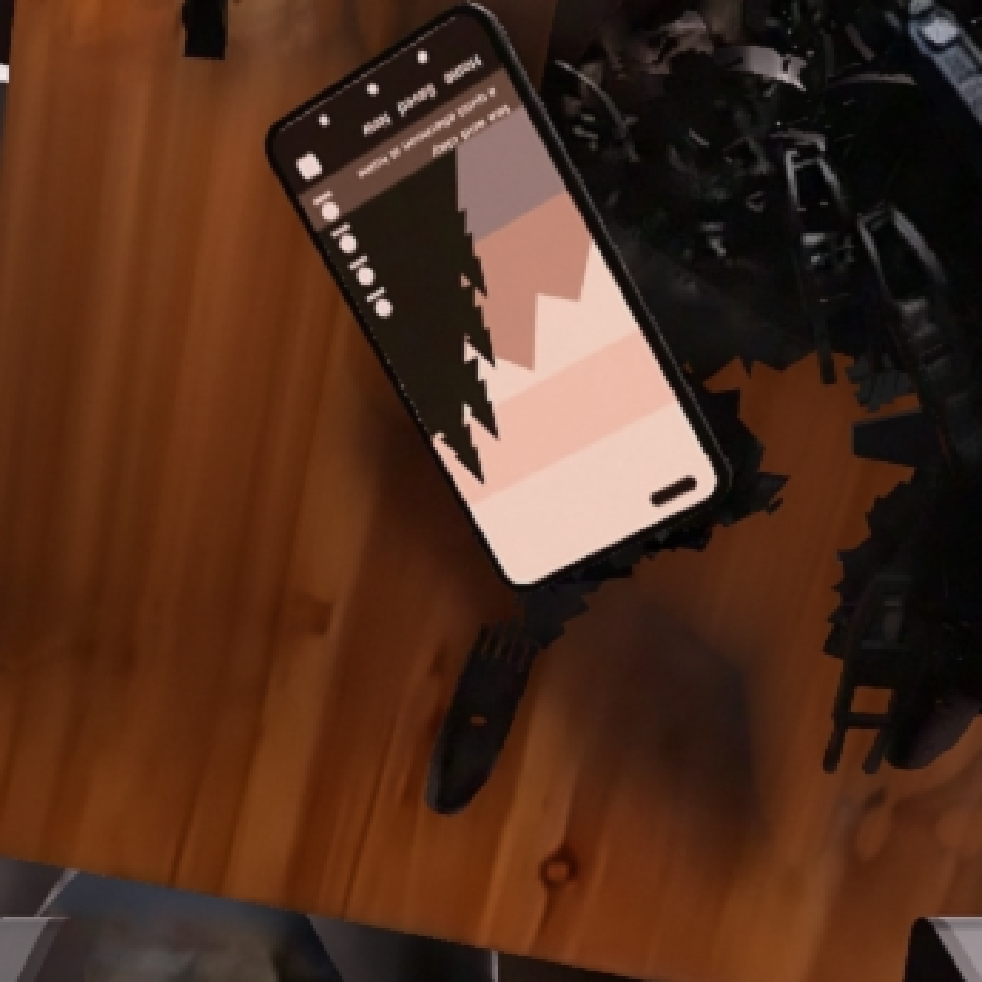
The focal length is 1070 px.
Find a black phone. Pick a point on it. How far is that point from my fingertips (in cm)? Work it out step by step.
Where the fingertips would meet: at (491, 942), depth ≈ 11.7 cm
Black phone: at (473, 149), depth ≈ 31.1 cm
Ahead = object depth − fingertip depth = 31.1 − 11.7 = 19.4 cm
Right of the fingertips ≈ 0.2 cm
Down from the fingertips ≈ -13.4 cm
Straight-line distance = √(ahead² + right² + down²) = √(19.4² + 0.2² + (-13.4)²) = 23.6 cm
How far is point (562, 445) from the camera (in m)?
0.326
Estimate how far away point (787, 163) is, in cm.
31.0
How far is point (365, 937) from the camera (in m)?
0.725
